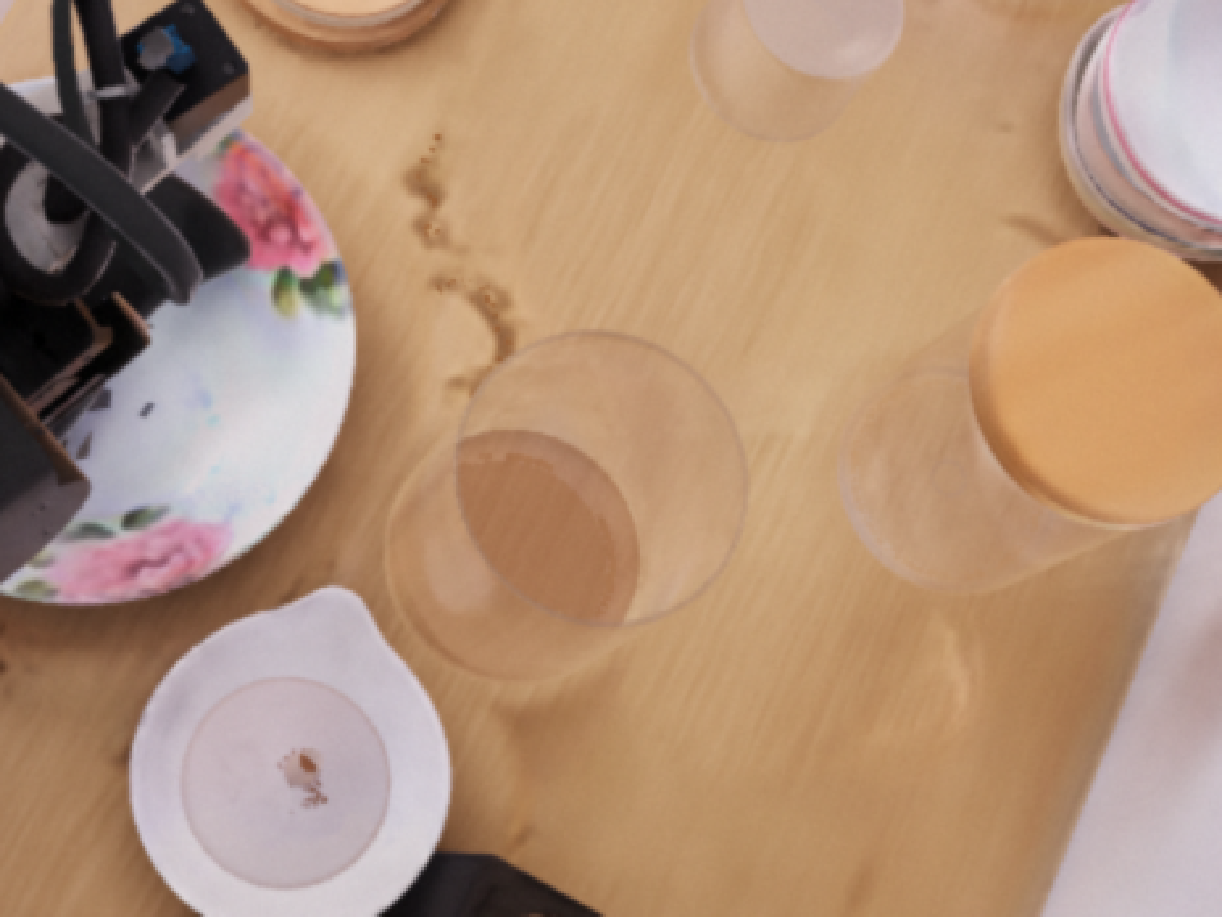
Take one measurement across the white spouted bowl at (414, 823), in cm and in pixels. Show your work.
True size ≈ 11.3 cm
Edges: (145, 849), (431, 705)
Size in the image = √((431 − 145)² + (849 − 705)²) = 320 px
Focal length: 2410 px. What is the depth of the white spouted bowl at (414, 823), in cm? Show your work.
Distance from the camera = focal length × true size ÷ size in the image = 2410 × 11.3 ÷ 320 = 85.1 cm
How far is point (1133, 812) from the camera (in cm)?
90.4
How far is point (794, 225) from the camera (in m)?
0.992
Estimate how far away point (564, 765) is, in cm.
91.5
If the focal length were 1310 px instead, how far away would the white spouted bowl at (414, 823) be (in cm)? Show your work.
Distance from the camera = focal length × true size ÷ size in the image = 1310 × 11.3 ÷ 320 = 46.3 cm
